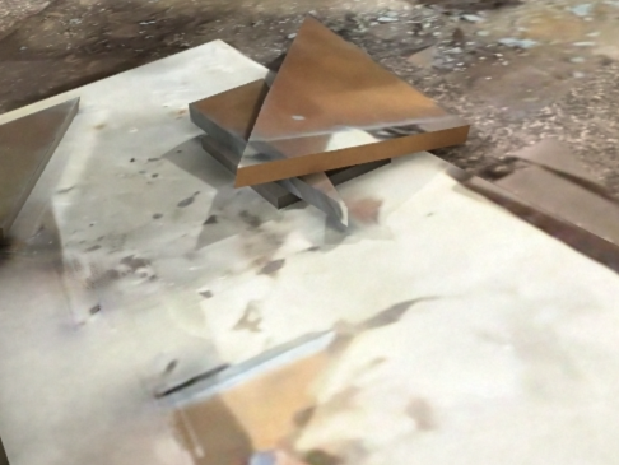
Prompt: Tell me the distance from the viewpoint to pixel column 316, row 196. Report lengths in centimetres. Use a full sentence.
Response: The distance between the lens and pixel column 316, row 196 is 84.3 cm.

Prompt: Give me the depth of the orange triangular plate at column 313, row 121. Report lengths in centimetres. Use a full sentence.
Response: The z-distance from the camera to the orange triangular plate at column 313, row 121 is 89.2 cm.

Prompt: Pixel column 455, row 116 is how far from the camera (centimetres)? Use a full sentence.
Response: The distance between the lens and pixel column 455, row 116 is 95.1 cm.

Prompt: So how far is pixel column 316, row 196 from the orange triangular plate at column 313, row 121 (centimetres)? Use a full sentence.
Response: The actual distance between pixel column 316, row 196 and the orange triangular plate at column 313, row 121 is close to 7.9 cm.

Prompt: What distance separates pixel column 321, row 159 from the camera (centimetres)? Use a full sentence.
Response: Seen from the camera, pixel column 321, row 159 lies at a depth of 85.2 cm.

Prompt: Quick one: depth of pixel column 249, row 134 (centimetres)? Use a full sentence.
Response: From the viewpoint of this photo, pixel column 249, row 134 is 91.5 cm away.

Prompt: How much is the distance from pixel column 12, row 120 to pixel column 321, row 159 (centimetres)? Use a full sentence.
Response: The distance from pixel column 12, row 120 to pixel column 321, row 159 is 32.1 cm.

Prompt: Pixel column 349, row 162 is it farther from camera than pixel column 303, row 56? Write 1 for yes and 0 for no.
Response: 0

